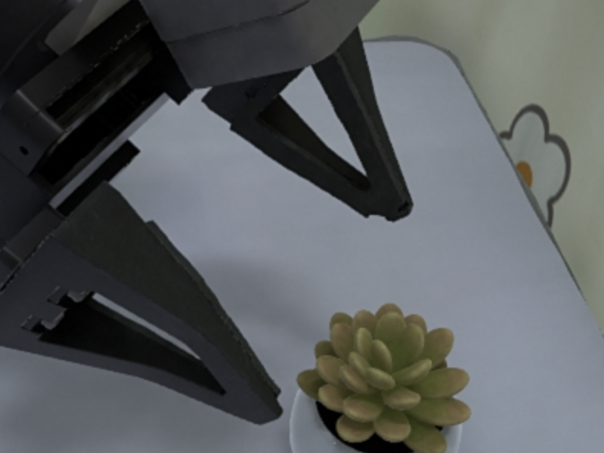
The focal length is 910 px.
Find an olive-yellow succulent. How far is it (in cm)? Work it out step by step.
Location: (369, 408)
Opposite edges: (298, 373), (458, 447)
Apparent size = sqrt((458 - 298)^2 + (447 - 373)^2) = 176 px
Actual size ≈ 6.3 cm
Distance = focal length * actual size / apparent size = 910 * 6.3 / 176 = 32.6 cm
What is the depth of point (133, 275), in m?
0.211
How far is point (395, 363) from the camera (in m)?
0.316
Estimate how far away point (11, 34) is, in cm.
22.6
